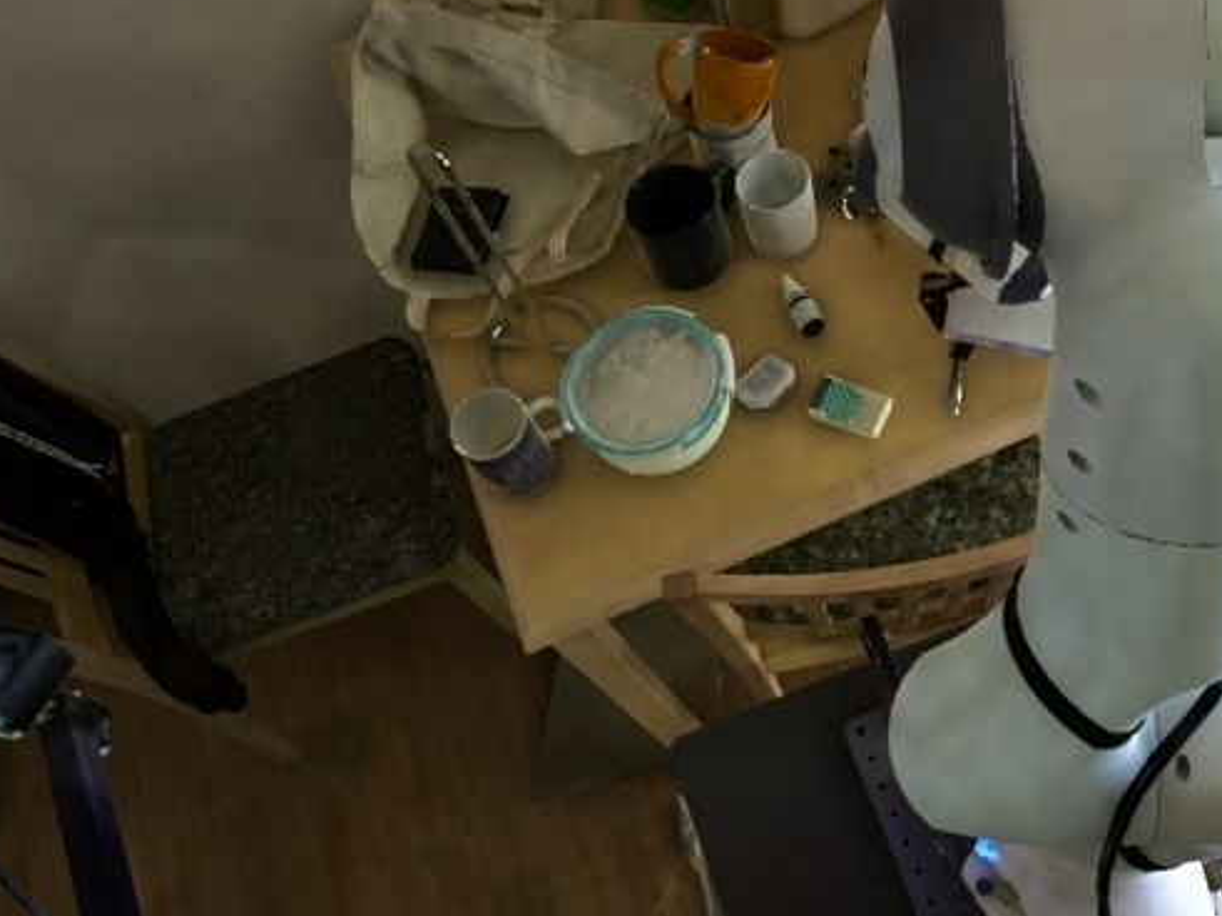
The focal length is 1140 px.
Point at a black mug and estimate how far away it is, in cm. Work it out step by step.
Location: (668, 212)
Endpoints: (680, 164), (680, 291)
Span in the image = 291 - 164 = 127 px
Physical span ≈ 12.8 cm
Distance = focal length * physical span / span in the image = 1140 * 12.8 / 127 = 114.9 cm
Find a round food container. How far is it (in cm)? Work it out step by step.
Location: (645, 382)
Endpoints: (597, 450), (695, 318)
Span in the image = sqrt((695 - 597)^2 + (450 - 318)^2) = 164 px
Physical span ≈ 16.2 cm
Distance = focal length * physical span / span in the image = 1140 * 16.2 / 164 = 112.6 cm
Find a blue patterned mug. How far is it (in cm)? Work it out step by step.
Location: (486, 424)
Endpoints: (450, 431), (552, 451)
Span in the image = sqrt((552 - 450)^2 + (451 - 431)^2) = 104 px
Physical span ≈ 10.1 cm
Distance = focal length * physical span / span in the image = 1140 * 10.1 / 104 = 110.7 cm
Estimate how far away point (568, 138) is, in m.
1.208
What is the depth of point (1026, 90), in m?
0.389
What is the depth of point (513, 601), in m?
1.120
